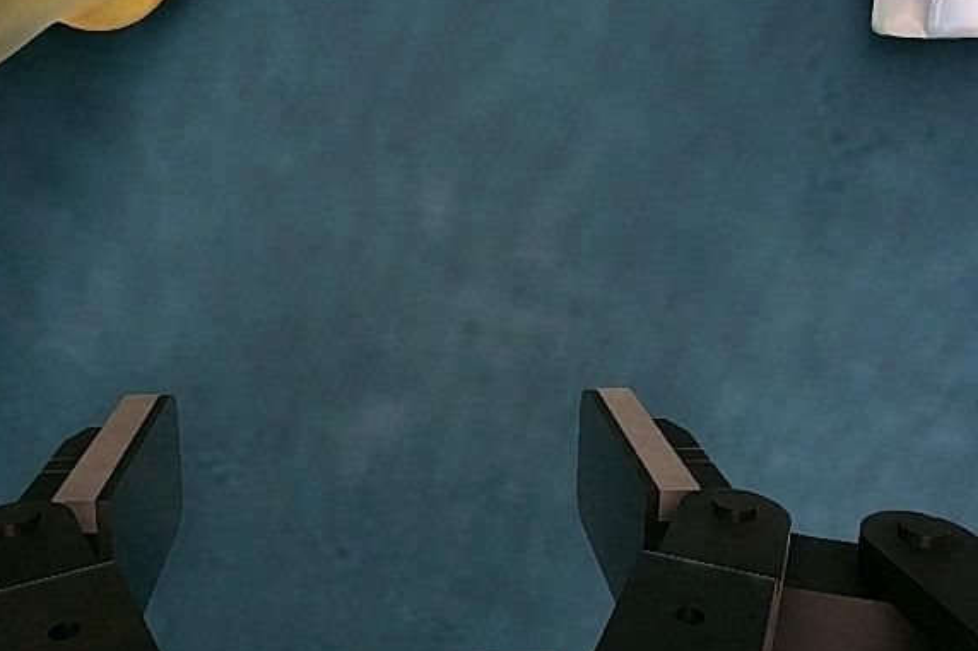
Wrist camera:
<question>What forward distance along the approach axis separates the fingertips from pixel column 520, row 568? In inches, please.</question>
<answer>Approximately 3 inches.</answer>
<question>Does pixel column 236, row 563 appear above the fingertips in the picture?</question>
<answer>No.</answer>
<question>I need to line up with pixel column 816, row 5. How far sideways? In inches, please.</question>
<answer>4 inches to the right.</answer>
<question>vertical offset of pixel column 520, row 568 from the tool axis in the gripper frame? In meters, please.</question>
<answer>In gripper coordinates, the vertical correction needed to align with pixel column 520, row 568 is 0.06 meters down.</answer>
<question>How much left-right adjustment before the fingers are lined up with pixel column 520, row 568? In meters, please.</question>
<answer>0.03 meters to the right to line up with pixel column 520, row 568.</answer>
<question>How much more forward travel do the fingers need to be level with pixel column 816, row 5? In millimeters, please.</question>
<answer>66 millimeters.</answer>
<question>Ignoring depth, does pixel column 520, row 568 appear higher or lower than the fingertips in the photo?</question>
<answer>Pixel column 520, row 568 is lower in the photo.</answer>
